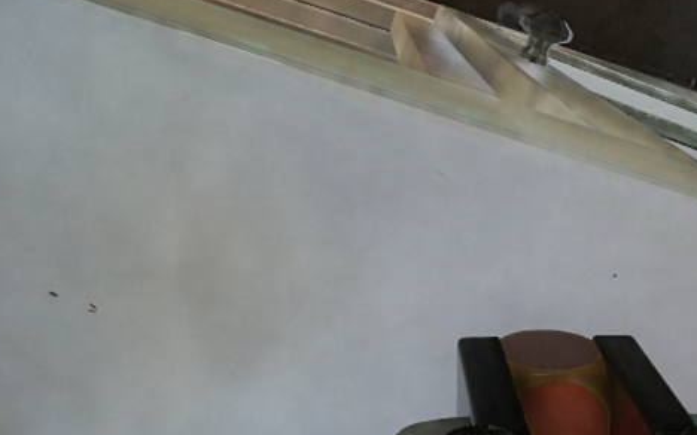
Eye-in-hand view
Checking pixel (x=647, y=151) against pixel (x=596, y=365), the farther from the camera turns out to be pixel (x=647, y=151).
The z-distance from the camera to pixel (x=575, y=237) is 22 cm.
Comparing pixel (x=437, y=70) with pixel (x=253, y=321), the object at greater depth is pixel (x=437, y=70).
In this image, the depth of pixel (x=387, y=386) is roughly 23 cm.
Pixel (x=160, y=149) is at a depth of 22 cm.
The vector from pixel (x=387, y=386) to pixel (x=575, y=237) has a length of 6 cm.
